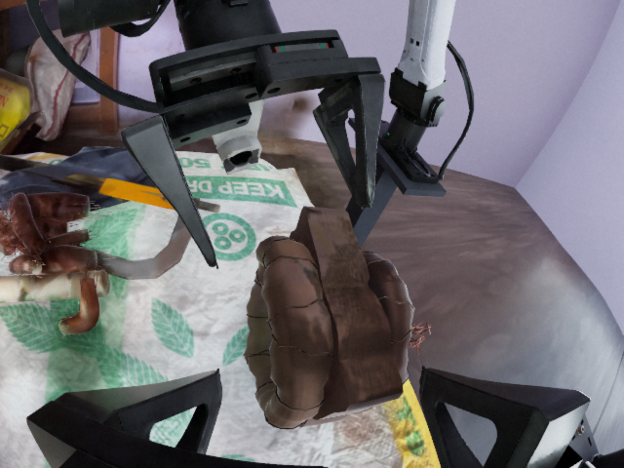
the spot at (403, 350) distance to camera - 12 cm
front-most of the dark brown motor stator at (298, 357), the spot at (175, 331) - the dark brown motor stator at (298, 357)
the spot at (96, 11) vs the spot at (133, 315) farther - the spot at (133, 315)
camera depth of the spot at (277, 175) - 36 cm
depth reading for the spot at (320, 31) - 12 cm
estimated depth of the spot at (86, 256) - 18 cm
